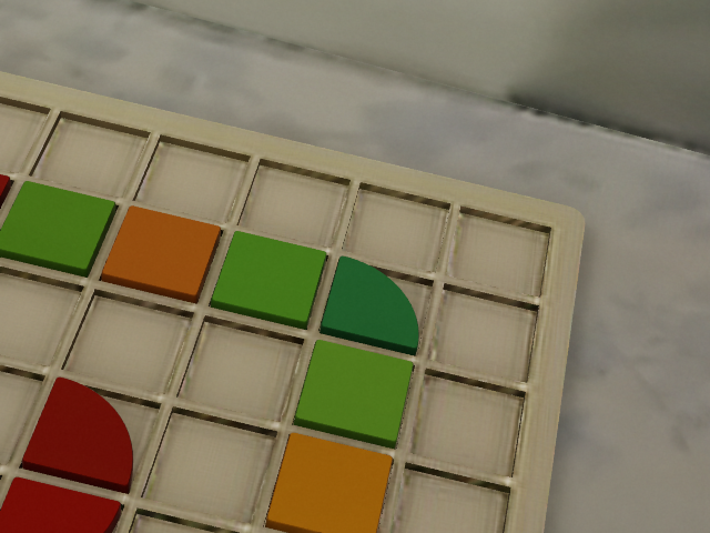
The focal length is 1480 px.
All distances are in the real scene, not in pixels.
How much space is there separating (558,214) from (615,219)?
0.020 m

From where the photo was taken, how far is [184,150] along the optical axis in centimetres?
42.1

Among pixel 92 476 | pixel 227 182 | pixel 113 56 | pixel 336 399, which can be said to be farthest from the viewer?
pixel 113 56

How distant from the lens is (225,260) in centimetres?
38.9

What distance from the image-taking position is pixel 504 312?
0.396 m

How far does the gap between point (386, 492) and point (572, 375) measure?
0.066 meters

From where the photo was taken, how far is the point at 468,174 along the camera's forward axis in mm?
433

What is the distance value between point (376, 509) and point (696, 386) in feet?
0.330

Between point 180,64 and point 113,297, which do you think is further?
point 180,64

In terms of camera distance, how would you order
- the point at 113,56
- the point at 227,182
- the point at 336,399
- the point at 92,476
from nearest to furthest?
the point at 92,476 < the point at 336,399 < the point at 227,182 < the point at 113,56

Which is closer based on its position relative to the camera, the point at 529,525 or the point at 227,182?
the point at 529,525

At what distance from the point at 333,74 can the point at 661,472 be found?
161 mm

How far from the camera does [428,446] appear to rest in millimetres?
365

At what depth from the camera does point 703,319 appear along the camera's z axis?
408 millimetres

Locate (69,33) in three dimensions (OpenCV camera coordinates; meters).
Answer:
(-0.087, -0.071, 0.451)

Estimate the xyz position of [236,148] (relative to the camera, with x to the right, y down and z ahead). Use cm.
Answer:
(-3.4, -3.4, 42.0)

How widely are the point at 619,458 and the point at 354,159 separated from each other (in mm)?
115

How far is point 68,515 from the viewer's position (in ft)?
1.095

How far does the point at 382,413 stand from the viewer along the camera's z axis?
1.192ft

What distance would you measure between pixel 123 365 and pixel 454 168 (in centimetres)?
12.1

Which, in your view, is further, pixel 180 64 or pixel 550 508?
pixel 180 64

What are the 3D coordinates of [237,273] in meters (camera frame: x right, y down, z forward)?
(-0.031, 0.002, 0.387)

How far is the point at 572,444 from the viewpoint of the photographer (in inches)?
14.74
